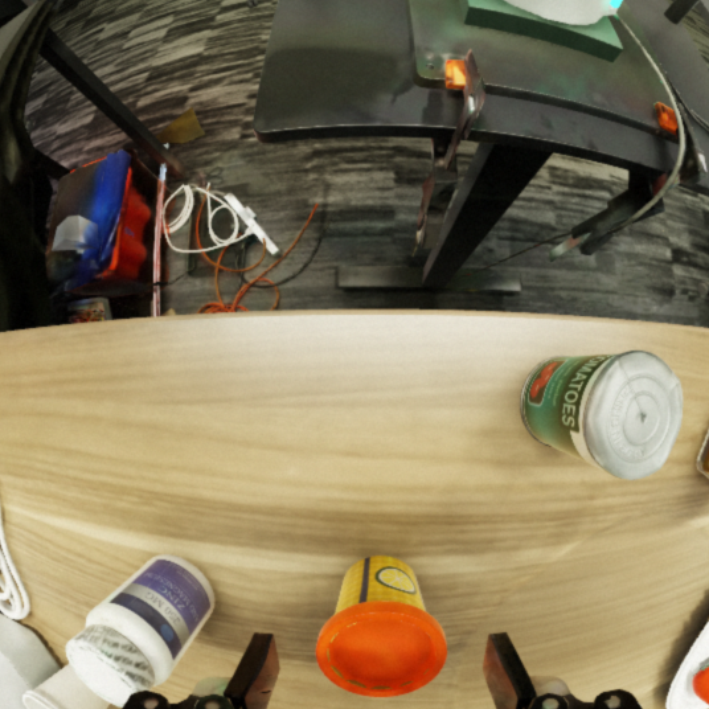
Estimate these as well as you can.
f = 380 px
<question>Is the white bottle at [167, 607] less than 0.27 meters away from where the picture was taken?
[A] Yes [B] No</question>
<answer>A</answer>
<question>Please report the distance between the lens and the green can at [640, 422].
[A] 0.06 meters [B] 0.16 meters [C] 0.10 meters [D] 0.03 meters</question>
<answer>C</answer>
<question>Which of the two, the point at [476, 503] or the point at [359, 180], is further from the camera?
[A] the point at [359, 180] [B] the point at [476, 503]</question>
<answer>A</answer>
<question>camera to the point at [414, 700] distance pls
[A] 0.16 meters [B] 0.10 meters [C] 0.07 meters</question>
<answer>A</answer>
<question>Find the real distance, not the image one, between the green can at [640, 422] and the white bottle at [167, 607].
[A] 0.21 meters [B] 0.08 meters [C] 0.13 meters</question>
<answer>A</answer>
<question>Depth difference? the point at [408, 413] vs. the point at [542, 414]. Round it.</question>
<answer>0.03 meters</answer>
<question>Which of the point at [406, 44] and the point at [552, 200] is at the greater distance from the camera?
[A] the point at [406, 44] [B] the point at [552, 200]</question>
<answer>B</answer>
